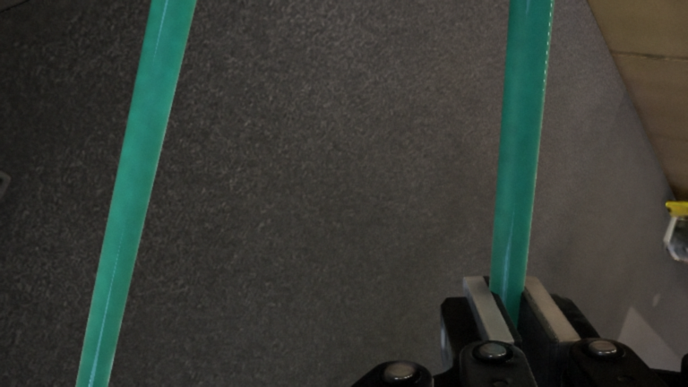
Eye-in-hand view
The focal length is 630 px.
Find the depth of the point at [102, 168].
Roughly 1.40 metres.

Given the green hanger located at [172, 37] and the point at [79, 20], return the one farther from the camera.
The point at [79, 20].

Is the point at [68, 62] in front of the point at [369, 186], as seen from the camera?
Yes.

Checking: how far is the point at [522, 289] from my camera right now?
Roughly 0.15 metres.

